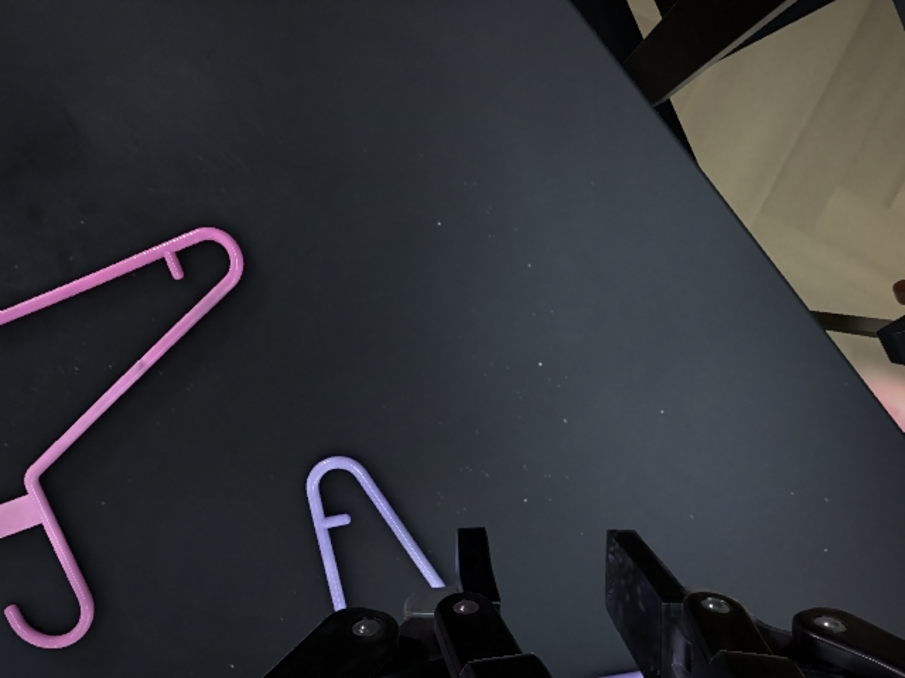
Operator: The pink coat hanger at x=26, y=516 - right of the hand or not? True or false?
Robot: False
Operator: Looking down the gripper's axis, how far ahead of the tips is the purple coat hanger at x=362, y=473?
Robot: 19.6cm
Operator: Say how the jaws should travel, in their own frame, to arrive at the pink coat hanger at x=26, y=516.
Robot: 26.5cm to the left, then 6.3cm down, then 20.8cm forward
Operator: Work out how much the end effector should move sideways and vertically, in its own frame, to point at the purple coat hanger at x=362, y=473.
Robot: 6.7cm to the left, then 3.6cm down
